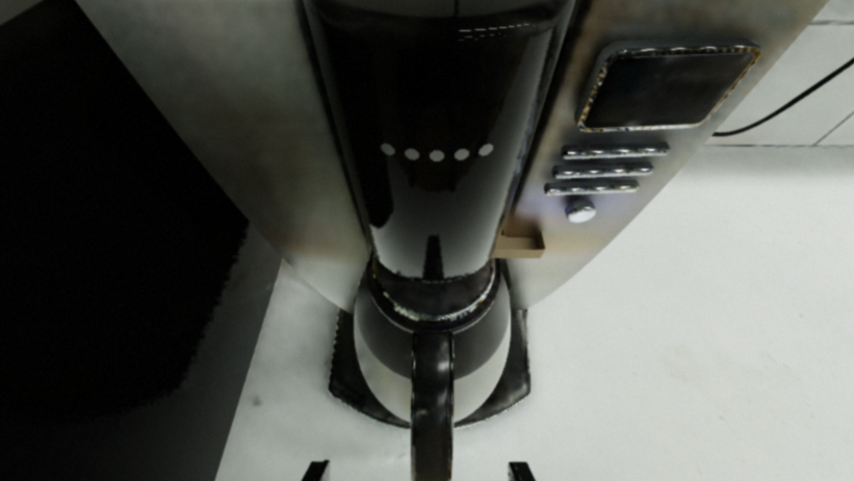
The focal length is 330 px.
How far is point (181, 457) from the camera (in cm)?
24.0
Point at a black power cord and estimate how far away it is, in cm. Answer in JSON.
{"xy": [812, 89], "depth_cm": 38.3}
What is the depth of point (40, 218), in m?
0.15
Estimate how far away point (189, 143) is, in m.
0.14
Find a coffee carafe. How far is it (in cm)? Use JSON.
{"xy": [407, 354], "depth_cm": 20.9}
